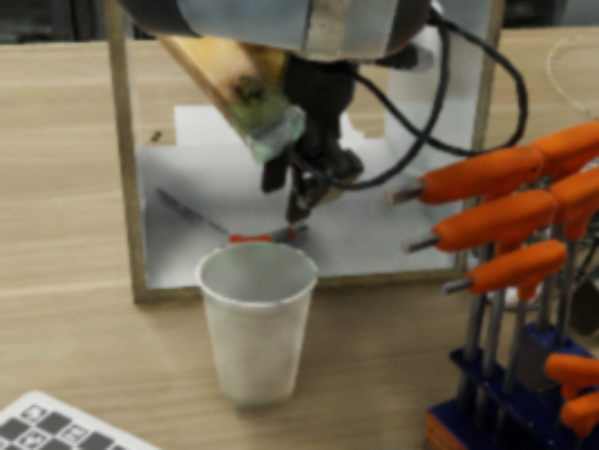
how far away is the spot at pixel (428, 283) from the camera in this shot 85.2 cm
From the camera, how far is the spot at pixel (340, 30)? 48.3 cm
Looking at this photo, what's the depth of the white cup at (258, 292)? 71.8 cm
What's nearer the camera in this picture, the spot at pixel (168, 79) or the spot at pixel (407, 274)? the spot at pixel (407, 274)
